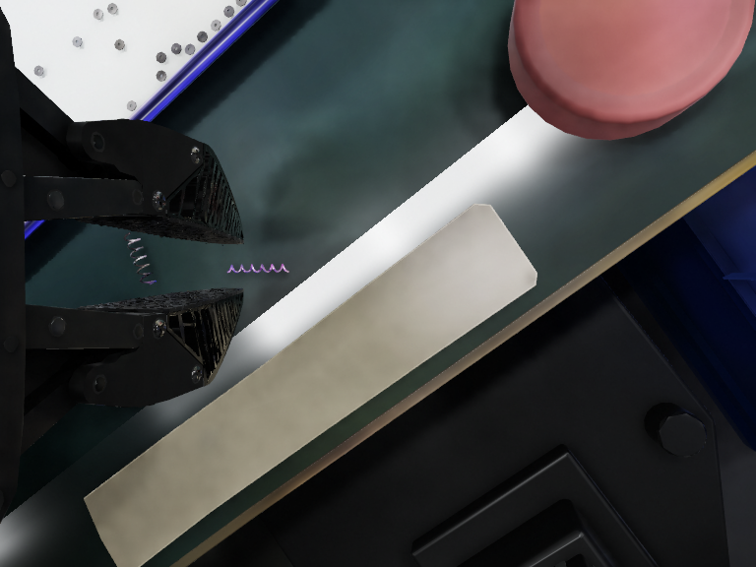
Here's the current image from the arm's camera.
the beige strip at (342, 347) sideways correction - Right: 41 mm
depth of the beige strip at (342, 347) - 214 mm
fingertip centering move for the spot at pixel (225, 457) - Left: 13 mm and down: 86 mm
